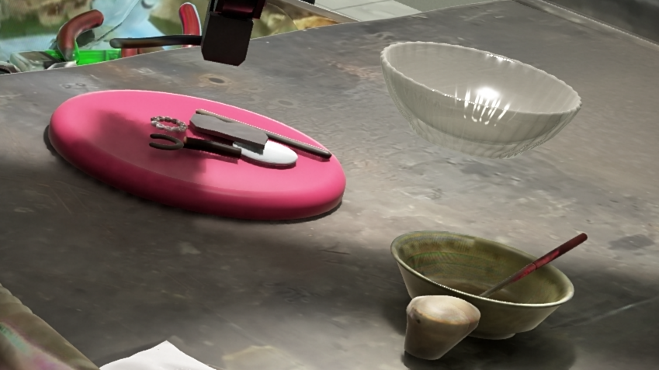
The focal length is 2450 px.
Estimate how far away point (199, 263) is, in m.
0.904
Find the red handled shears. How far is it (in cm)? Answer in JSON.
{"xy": [66, 30], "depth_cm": 139.8}
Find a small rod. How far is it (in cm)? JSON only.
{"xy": [188, 37], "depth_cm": 97.9}
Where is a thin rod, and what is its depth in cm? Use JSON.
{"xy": [318, 150], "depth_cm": 102.0}
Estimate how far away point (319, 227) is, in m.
0.970
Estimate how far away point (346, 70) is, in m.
1.194
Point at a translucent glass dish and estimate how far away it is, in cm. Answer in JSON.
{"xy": [511, 100], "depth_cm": 115.6}
